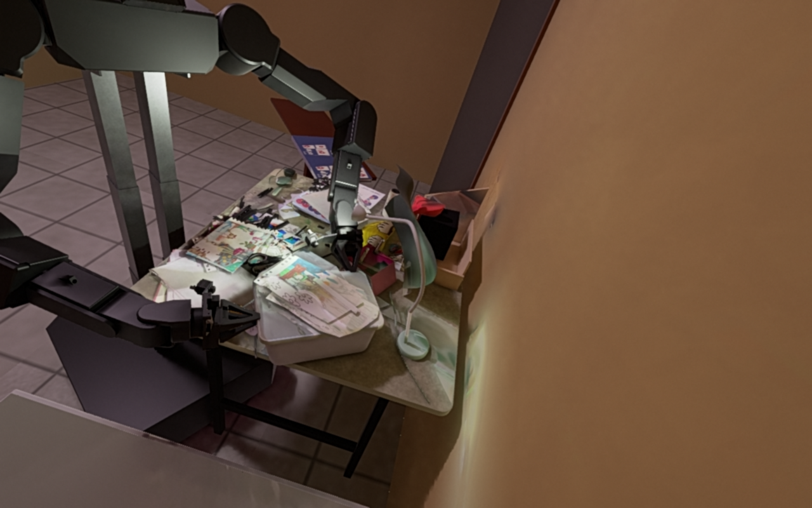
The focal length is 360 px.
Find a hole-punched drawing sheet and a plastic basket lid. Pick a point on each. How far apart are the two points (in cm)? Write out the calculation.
Hole-punched drawing sheet: at (326, 310), depth ≈ 77.6 cm
Plastic basket lid: at (279, 330), depth ≈ 71.6 cm
Gap across the image ≈ 8.7 cm
Depth gap = 77.6 - 71.6 = 6.0 cm
Distance = √(gap across the image² + depth gap²) = √(8.7² + 6.0²) = 10.6 cm
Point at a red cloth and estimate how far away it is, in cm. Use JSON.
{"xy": [427, 207], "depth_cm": 112.8}
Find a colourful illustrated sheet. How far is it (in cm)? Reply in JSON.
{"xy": [246, 239], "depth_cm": 101.6}
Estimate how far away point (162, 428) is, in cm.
115.6
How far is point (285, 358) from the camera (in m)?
0.76
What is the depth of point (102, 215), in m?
2.02
